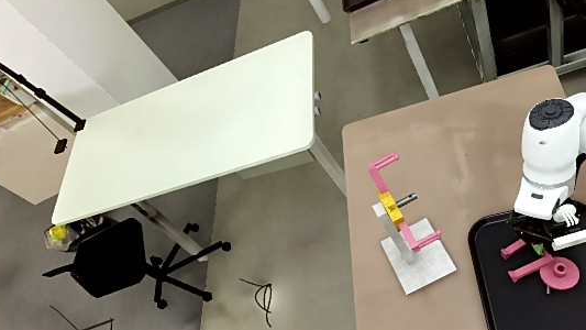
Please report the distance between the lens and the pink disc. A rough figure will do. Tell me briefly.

The depth of the pink disc is 103 cm.

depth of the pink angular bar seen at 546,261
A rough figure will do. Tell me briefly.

From the lens, the pink angular bar seen at 546,261 is about 105 cm away.

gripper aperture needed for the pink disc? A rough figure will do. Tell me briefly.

A grasp on the pink disc requires a jaw opening of about 8 cm.

